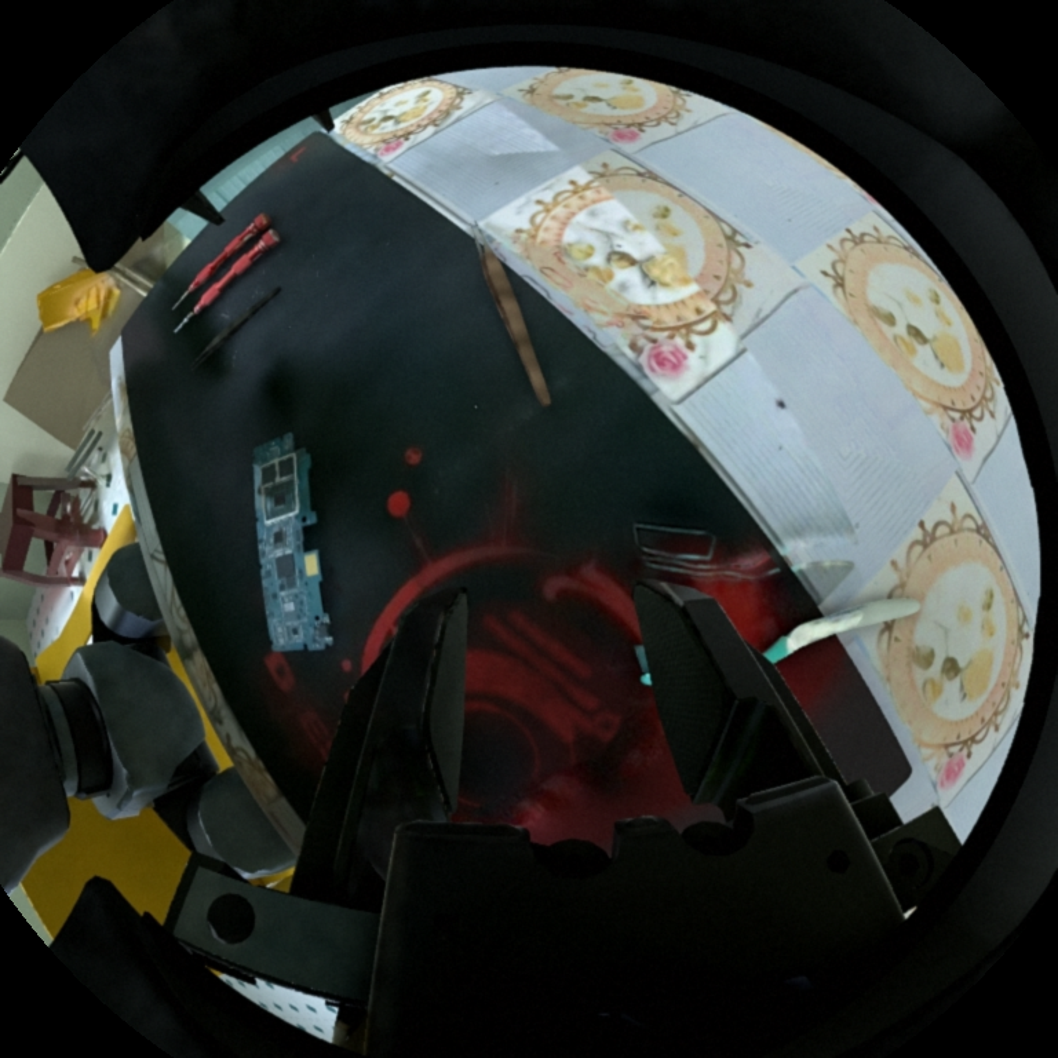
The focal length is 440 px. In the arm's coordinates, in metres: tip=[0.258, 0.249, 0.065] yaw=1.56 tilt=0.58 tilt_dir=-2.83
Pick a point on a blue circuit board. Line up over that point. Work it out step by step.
Blue circuit board: at (276, 496)
Spot straight below the gripper: (577, 588)
Gap right in the picture ~ -0.165 m
Gap up in the picture ~ 0.050 m
Picture right, in the arm's axes = (cos(yaw), sin(yaw)) = (cos(1.56), sin(1.56)) = (0.011, 1.000)
Picture up, in the arm's axes = (-sin(yaw), cos(yaw)) = (-1.000, 0.011)
Move = gap right * picture right + gap up * picture up = -0.165 * (0.011, 1.000) + 0.050 * (-1.000, 0.011) = (-0.052, -0.164) m
Target = tip + move = (0.258, 0.249) + (-0.052, -0.164) = (0.206, 0.085) m
Distance to move = sqrt((-0.052)**2 + (-0.164)**2) = 0.172 m
Lined up before moving (within 0.02 m)? 0.172 >= 0.02, so no
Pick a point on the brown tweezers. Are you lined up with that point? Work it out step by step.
Brown tweezers: at (525, 347)
Spot straight below the gripper: (577, 588)
Gap right in the picture ~ -0.020 m
Gap up in the picture ~ 0.115 m
Picture right, in the arm's axes = (cos(yaw), sin(yaw)) = (cos(1.56), sin(1.56)) = (0.011, 1.000)
Picture up, in the arm's axes = (-sin(yaw), cos(yaw)) = (-1.000, 0.011)
Move = gap right * picture right + gap up * picture up = -0.020 * (0.011, 1.000) + 0.115 * (-1.000, 0.011) = (-0.115, -0.019) m
Target = tip + move = (0.258, 0.249) + (-0.115, -0.019) = (0.143, 0.230) m
Distance to move = sqrt((-0.115)**2 + (-0.019)**2) = 0.117 m
Lined up (within 0.02 m)? 0.117 >= 0.02, so no
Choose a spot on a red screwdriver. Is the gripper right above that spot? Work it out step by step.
Red screwdriver: at (244, 263)
Spot straight below the gripper: (577, 588)
Gap right in the picture ~ -0.243 m
Gap up in the picture ~ 0.244 m
Picture right, in the arm's axes = (cos(yaw), sin(yaw)) = (cos(1.56), sin(1.56)) = (0.011, 1.000)
Picture up, in the arm's axes = (-sin(yaw), cos(yaw)) = (-1.000, 0.011)
Move = gap right * picture right + gap up * picture up = -0.243 * (0.011, 1.000) + 0.244 * (-1.000, 0.011) = (-0.247, -0.240) m
Target = tip + move = (0.258, 0.249) + (-0.247, -0.240) = (0.011, 0.009) m
Distance to move = sqrt((-0.247)**2 + (-0.240)**2) = 0.344 m
Lined up (within 0.02 m)? 0.344 >= 0.02, so no
